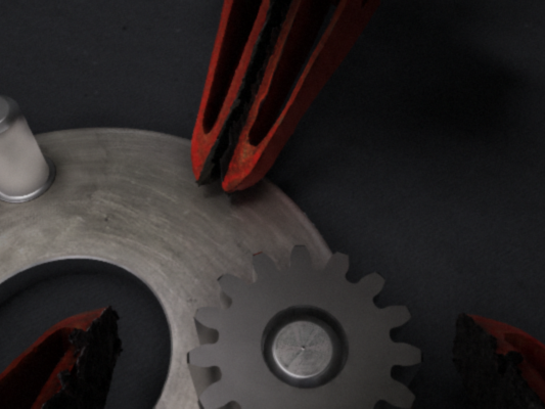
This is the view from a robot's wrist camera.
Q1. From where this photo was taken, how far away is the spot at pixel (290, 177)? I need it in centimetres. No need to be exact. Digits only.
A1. 17

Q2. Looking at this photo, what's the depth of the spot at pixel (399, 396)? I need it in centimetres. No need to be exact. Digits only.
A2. 10

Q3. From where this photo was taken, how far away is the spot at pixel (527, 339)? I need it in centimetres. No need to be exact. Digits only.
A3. 10

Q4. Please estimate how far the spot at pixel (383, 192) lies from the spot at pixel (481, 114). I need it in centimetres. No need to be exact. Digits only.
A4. 5

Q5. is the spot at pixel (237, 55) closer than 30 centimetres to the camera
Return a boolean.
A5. true

